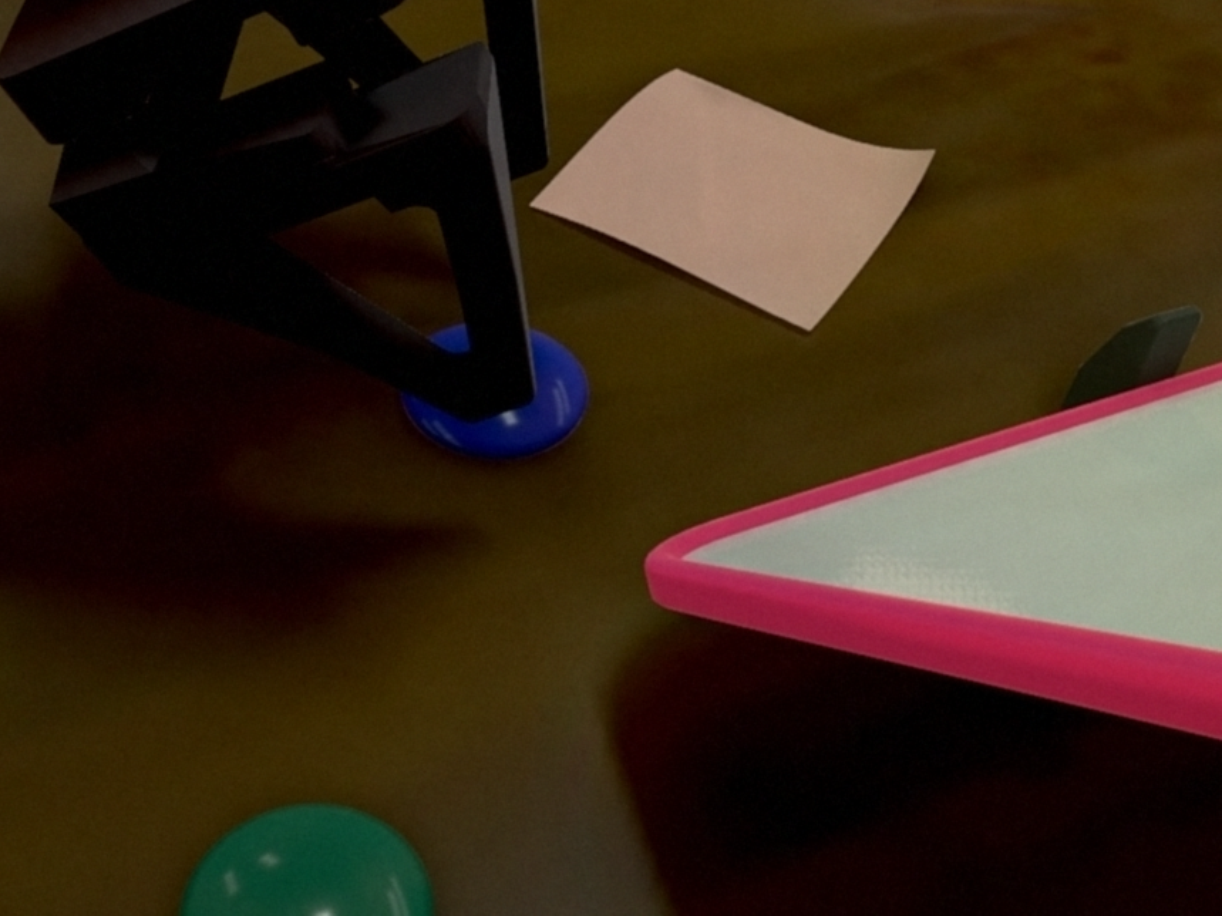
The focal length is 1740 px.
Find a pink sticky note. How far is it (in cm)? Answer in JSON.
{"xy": [773, 205], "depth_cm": 42.6}
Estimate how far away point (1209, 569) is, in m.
0.22
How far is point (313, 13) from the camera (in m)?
0.25
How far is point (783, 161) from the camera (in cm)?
43.9
